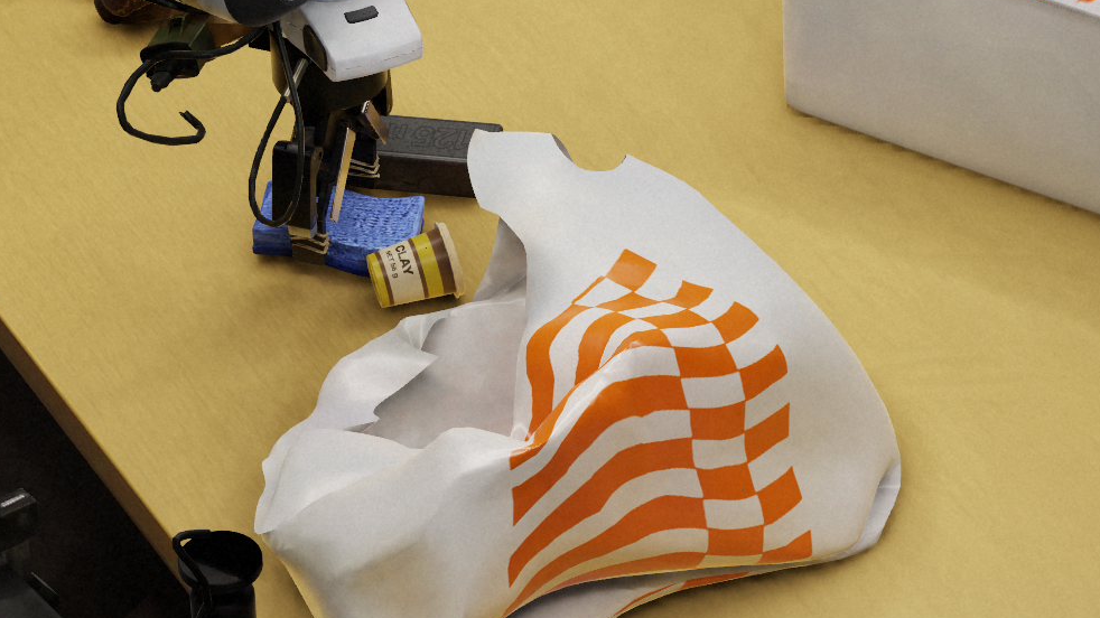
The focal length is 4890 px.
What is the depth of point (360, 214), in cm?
326.5
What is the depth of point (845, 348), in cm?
302.3
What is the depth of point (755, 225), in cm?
327.8
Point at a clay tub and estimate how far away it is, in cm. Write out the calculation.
Pixel: (406, 281)
Endpoints: (402, 241), (418, 299)
Apparent span = sqrt((418 - 402)^2 + (299 - 241)^2) = 60 px
Real span ≈ 4.0 cm
Depth = focal length * real span / apparent span = 4890 * 4.0 / 60 = 326.0 cm
